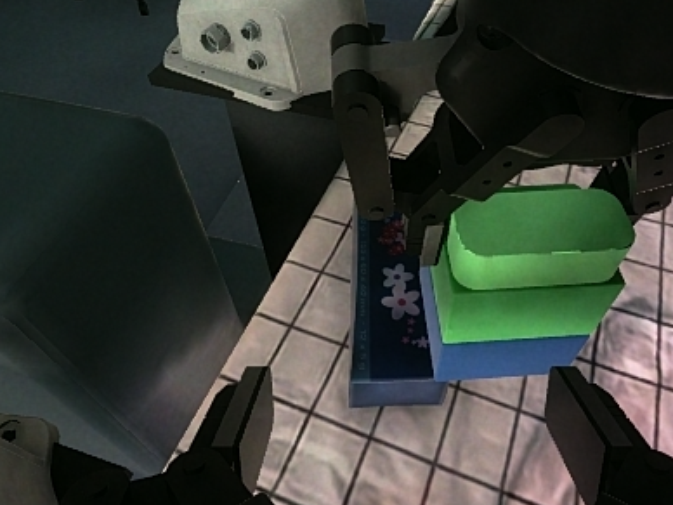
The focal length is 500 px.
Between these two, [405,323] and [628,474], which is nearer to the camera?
[628,474]

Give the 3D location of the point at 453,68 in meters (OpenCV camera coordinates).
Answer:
(0.027, -0.043, 0.113)

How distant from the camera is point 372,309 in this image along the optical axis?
0.296 m

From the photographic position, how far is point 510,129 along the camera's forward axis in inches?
4.92

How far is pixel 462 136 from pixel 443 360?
0.104 m

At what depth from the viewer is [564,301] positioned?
178 mm

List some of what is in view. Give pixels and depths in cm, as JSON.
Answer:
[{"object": "green blue block", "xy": [446, 370], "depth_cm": 22.4}]

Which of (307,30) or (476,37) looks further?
(307,30)

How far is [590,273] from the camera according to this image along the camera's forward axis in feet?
0.546

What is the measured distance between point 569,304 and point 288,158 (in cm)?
42.4

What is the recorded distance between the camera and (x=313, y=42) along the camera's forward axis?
1.483 ft

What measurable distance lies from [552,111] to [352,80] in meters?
0.048

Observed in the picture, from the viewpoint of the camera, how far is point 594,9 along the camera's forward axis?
0.252 ft

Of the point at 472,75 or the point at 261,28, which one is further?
the point at 261,28

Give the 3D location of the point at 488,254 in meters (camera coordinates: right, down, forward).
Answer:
(0.049, 0.000, 0.159)

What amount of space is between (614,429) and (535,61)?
3.54 inches

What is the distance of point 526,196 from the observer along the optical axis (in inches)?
6.78

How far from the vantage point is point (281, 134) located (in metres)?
0.536
